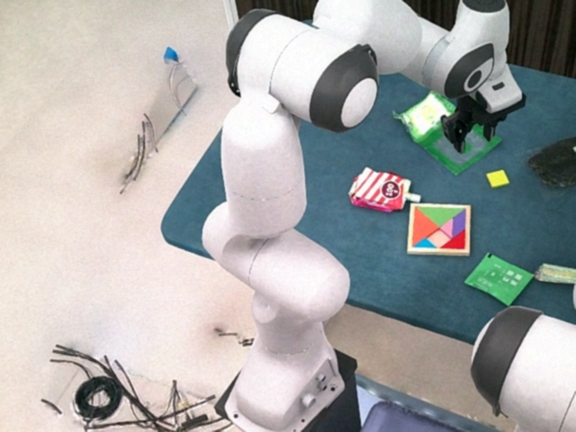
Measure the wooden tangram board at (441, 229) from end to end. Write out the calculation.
True span: about 11.8 cm
Opposite edges: (408, 228), (469, 230)
Span in the image = sqrt((469 - 408)^2 + (230 - 228)^2) = 61 px
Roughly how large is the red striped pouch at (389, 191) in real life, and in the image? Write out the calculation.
True span: about 12.5 cm
Opposite edges: (352, 184), (410, 196)
Span in the image = sqrt((410 - 352)^2 + (196 - 184)^2) = 59 px
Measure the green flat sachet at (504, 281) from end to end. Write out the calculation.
True span: about 9.5 cm
Opposite edges: (477, 267), (521, 290)
Span in the image = sqrt((521 - 477)^2 + (290 - 267)^2) = 50 px
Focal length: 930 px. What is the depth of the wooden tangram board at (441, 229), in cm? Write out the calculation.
Distance = focal length * true span / span in the image = 930 * 11.8 / 61 = 179.9 cm
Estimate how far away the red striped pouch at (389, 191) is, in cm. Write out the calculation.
Distance = focal length * true span / span in the image = 930 * 12.5 / 59 = 197.0 cm
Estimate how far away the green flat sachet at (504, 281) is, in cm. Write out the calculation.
Distance = focal length * true span / span in the image = 930 * 9.5 / 50 = 176.7 cm
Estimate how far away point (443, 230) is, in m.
1.828
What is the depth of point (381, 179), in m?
1.895
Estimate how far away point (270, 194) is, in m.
1.221
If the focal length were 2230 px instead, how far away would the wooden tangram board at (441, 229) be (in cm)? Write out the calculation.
Distance = focal length * true span / span in the image = 2230 * 11.8 / 61 = 431.4 cm
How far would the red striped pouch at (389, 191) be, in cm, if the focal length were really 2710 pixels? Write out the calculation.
Distance = focal length * true span / span in the image = 2710 * 12.5 / 59 = 574.2 cm
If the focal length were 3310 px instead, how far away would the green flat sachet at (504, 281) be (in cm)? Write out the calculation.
Distance = focal length * true span / span in the image = 3310 * 9.5 / 50 = 628.9 cm
